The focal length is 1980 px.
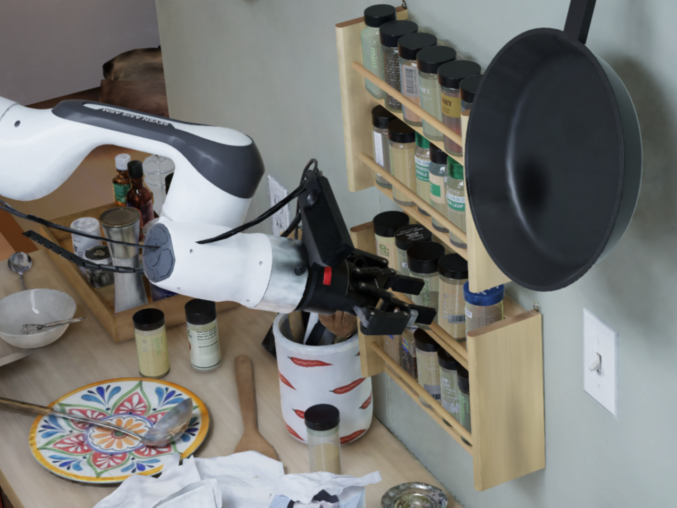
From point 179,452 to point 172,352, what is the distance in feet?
0.99

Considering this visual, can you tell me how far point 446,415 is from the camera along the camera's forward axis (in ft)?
8.28

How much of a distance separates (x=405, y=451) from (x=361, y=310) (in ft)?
2.02

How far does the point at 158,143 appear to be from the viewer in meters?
2.30

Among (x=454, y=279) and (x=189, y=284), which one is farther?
(x=454, y=279)

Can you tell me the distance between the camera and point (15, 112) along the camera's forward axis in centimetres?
234.6

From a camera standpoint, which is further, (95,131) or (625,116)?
(95,131)

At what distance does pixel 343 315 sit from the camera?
109.16 inches

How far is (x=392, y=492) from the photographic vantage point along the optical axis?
2.76 m

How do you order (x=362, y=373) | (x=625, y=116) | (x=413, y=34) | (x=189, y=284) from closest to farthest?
(x=625, y=116), (x=189, y=284), (x=413, y=34), (x=362, y=373)

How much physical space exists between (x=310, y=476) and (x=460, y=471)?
0.840 feet

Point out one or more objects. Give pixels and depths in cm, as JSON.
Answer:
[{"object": "wall spice rack", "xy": [500, 376], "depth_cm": 239.9}, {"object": "pan", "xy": [553, 168], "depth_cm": 206.9}, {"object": "wooden spoon", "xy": [251, 437], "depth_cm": 291.9}]

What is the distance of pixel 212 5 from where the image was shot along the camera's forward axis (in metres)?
3.13

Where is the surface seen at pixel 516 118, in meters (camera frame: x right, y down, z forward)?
(0.191, -0.146, 2.118)

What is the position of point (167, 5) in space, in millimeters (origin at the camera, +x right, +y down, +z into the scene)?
(-288, -420, 3332)

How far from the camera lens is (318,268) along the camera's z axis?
2283 millimetres

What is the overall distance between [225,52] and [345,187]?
417 mm

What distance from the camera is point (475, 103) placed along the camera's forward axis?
6.927 feet
